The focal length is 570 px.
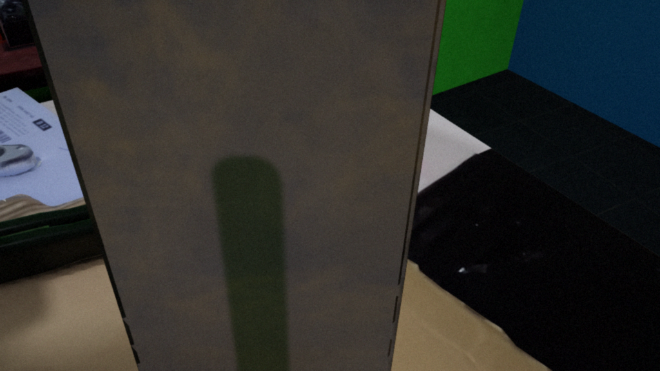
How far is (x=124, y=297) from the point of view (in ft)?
0.395

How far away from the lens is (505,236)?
19.50 inches

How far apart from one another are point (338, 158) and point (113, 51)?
0.039 m

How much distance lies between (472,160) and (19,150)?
1.458 feet

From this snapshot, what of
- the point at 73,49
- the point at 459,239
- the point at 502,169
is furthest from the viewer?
the point at 502,169

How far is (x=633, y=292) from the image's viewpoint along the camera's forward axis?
1.470ft

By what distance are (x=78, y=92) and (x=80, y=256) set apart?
385 millimetres

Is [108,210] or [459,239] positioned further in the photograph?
[459,239]

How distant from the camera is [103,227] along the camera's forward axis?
0.108m

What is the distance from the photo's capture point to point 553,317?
42.7 cm

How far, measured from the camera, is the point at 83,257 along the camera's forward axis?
44.0 cm

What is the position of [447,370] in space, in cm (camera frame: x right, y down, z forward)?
(7.7, 12.1, 37.6)

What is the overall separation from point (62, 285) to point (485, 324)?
0.311 metres

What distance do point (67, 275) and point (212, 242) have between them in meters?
0.373

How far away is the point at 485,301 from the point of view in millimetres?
437

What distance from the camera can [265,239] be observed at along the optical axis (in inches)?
4.29

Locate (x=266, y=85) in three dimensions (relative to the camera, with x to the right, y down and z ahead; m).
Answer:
(-0.010, -0.015, 0.089)

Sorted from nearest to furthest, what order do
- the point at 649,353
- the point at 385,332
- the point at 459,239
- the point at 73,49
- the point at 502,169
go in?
the point at 73,49
the point at 385,332
the point at 649,353
the point at 459,239
the point at 502,169

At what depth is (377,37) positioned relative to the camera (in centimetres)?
8.3

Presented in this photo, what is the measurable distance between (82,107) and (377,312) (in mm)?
70

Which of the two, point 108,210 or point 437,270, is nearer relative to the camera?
point 108,210

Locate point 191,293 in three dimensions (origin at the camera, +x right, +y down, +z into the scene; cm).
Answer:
(-2.9, 2.2, 11.9)

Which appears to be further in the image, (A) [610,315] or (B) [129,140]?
(A) [610,315]
